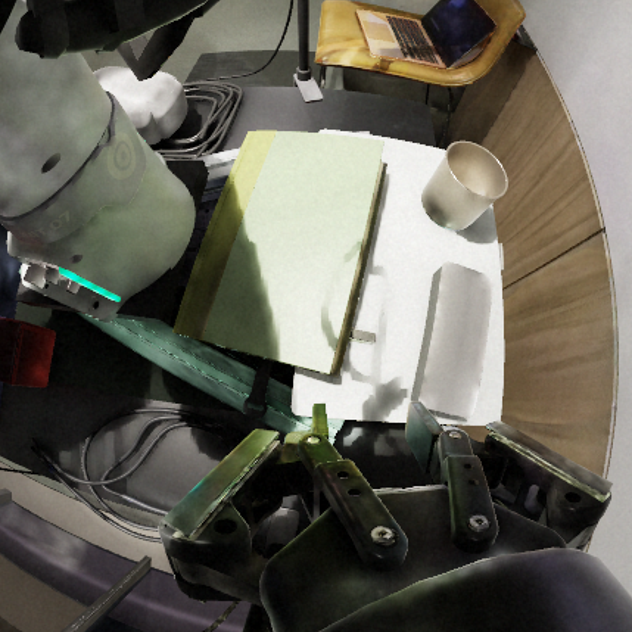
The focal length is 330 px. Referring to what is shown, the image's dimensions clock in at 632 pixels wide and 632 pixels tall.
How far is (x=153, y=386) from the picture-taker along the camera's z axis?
0.316 metres

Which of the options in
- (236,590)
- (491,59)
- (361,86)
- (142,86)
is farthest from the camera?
(361,86)

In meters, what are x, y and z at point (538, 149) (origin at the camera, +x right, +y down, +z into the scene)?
(0.555, -0.425, 0.637)

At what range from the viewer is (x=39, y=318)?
0.329m

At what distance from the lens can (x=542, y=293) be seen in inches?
24.58

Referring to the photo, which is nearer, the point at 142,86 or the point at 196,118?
the point at 142,86

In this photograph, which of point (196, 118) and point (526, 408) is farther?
point (526, 408)

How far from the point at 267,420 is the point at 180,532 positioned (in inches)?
8.44

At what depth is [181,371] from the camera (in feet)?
0.922

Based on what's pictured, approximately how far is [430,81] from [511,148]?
0.302 meters

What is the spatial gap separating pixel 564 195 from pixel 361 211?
598mm

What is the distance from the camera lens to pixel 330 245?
260mm

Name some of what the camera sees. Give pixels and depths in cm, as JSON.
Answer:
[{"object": "laptop", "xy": [417, 40], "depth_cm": 71.8}, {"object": "grey rectangular block", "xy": [455, 286], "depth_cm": 27.0}, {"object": "metal cylindrical container", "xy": [466, 173], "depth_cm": 29.8}, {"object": "yellow chair", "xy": [338, 25], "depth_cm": 74.8}, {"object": "red box", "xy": [27, 343], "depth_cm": 27.1}, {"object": "green book", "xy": [240, 286], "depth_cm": 26.5}]

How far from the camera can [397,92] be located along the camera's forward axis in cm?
121.8

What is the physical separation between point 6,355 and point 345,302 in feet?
1.188

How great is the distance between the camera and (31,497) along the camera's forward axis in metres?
1.076

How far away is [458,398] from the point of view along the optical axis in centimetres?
24.9

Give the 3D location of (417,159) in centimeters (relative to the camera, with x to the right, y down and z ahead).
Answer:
(11.3, -17.4, 33.3)
